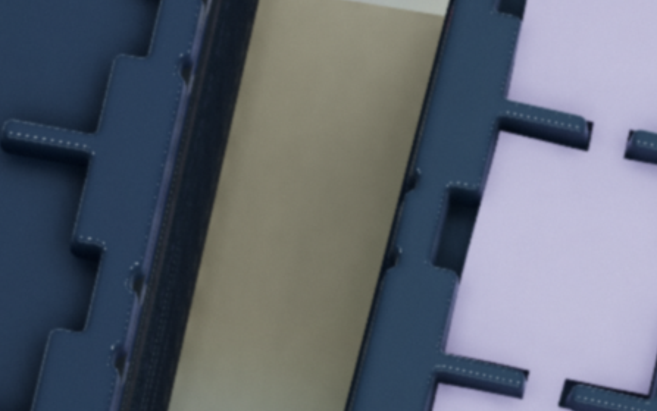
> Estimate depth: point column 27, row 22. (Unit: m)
2.01 meters
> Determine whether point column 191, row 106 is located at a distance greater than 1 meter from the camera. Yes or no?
yes
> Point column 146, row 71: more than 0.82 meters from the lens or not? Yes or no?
yes
